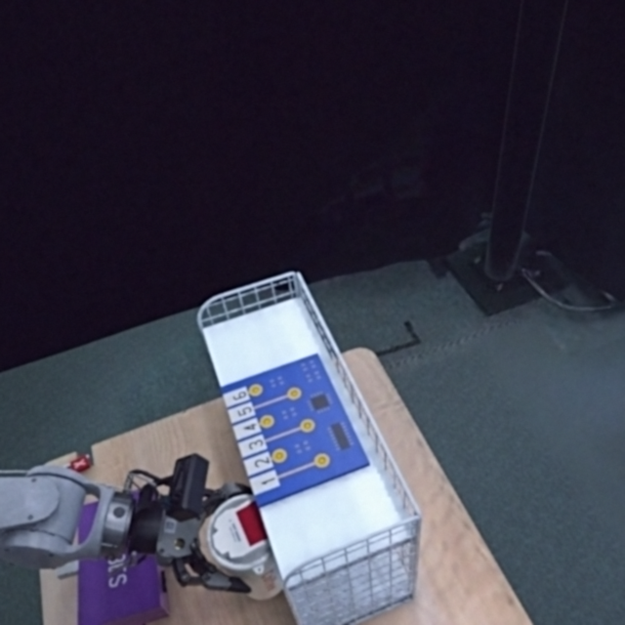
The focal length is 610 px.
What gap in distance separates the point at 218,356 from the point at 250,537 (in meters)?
0.25

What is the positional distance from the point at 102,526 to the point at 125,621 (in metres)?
0.20

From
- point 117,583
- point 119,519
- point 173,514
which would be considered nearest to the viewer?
point 173,514

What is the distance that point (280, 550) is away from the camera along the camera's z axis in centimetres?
66.3

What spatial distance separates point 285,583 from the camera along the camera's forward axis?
61.2 cm

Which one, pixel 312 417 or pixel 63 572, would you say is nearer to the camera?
pixel 312 417

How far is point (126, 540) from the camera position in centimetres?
69.9

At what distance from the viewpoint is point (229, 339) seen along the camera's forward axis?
872 mm

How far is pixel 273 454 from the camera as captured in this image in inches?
28.88

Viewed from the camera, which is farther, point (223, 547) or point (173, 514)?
point (223, 547)

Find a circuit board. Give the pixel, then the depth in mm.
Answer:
(276,431), 755 mm

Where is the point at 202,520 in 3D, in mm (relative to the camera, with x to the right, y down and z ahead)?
(-133, 250, 737)

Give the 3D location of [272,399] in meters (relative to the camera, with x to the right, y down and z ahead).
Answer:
(-0.051, 0.113, 0.787)

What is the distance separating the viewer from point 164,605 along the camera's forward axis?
31.89 inches

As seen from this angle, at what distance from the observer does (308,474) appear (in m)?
0.71

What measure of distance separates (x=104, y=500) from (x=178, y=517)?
10.8cm

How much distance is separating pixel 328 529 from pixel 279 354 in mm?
256

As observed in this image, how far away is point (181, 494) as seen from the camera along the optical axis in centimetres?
65.2
